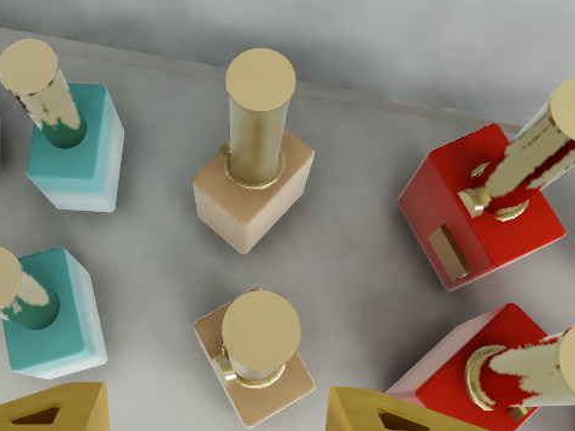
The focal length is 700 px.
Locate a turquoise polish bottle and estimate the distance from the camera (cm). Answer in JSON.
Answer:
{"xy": [94, 173], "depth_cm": 19.9}

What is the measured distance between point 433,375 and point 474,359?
0.011 meters

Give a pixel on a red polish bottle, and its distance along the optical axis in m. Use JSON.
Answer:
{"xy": [473, 242], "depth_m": 0.200}

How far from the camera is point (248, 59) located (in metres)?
0.151

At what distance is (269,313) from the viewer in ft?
0.448

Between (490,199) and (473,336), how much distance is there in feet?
0.117

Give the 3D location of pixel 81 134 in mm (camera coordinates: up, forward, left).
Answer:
(24, 197, 60)

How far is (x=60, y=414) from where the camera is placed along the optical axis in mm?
75

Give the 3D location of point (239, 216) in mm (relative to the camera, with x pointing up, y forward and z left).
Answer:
(0, 198, 14)

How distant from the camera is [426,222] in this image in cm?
22.5

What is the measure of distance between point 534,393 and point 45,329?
0.392 ft

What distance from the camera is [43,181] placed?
20.0 centimetres

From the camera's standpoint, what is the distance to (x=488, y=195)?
190 mm

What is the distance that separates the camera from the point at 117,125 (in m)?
0.227

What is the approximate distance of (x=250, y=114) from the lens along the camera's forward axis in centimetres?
15.2
